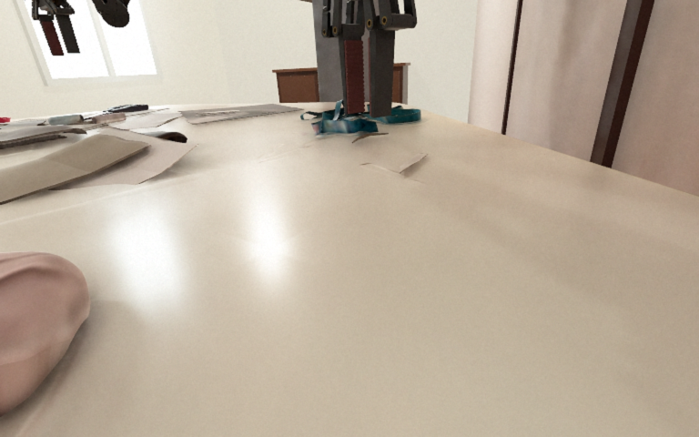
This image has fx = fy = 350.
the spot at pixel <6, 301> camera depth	9.3 cm
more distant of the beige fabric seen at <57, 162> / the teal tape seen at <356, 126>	the teal tape
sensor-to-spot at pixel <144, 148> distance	31.1 cm
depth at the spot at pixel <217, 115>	65.4 cm
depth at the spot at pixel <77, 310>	10.9 cm
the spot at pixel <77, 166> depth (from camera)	29.6 cm
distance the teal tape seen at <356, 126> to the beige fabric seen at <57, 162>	29.4 cm
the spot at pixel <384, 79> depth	32.7 cm
